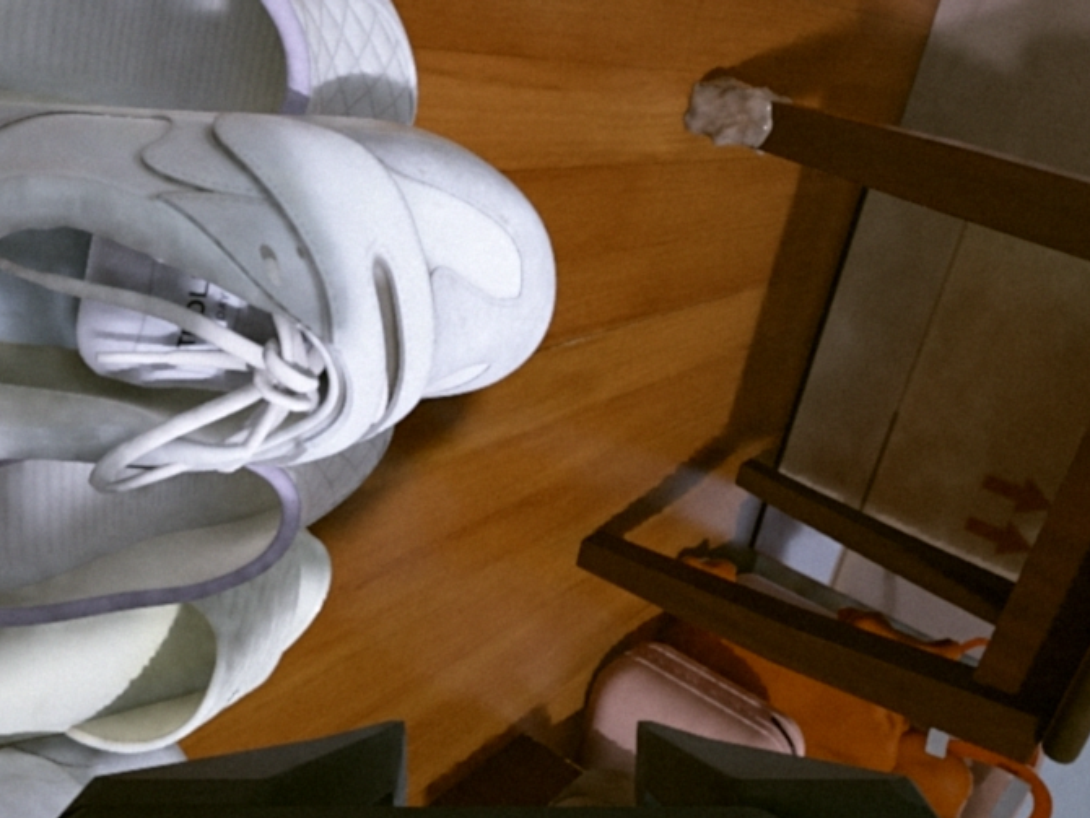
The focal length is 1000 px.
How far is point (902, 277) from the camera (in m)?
1.16
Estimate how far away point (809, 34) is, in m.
0.89
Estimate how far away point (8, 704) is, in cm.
44.8
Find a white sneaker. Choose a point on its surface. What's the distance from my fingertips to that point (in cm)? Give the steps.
Where the fingertips would meet: pixel (521, 757), depth ≈ 17.3 cm
White sneaker: pixel (88, 342), depth ≈ 29.5 cm
Ahead = object depth − fingertip depth = 29.5 − 17.3 = 12.2 cm
Right of the fingertips ≈ -13.1 cm
Down from the fingertips ≈ -8.7 cm
Straight-line distance = √(ahead² + right² + down²) = √(12.2² + (-13.1)² + (-8.7)²) = 19.9 cm
